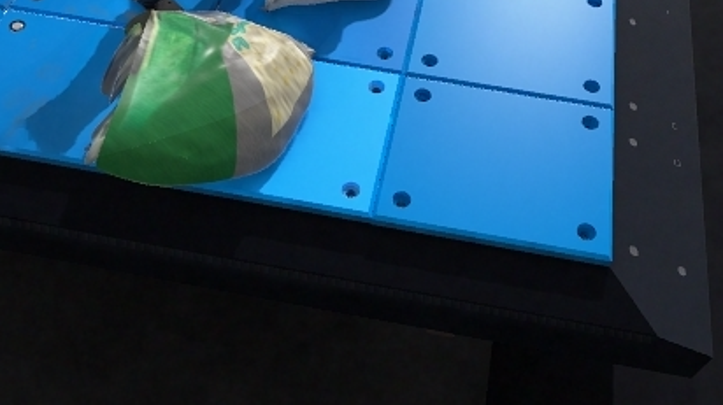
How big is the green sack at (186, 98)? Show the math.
Actual size ≈ 42.0 cm
Endpoints: (102, 80), (300, 123)
Apparent size = √((300 - 102)² + (123 - 80)²) = 203 px
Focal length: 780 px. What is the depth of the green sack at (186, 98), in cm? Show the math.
Depth = focal length · actual size / apparent size = 780 · 42.0 / 203 = 161.4 cm
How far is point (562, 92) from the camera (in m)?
1.84
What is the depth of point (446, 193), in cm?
165.7
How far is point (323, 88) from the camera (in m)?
1.81
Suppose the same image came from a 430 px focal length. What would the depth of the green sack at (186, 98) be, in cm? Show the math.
Depth = focal length · actual size / apparent size = 430 · 42.0 / 203 = 89.0 cm
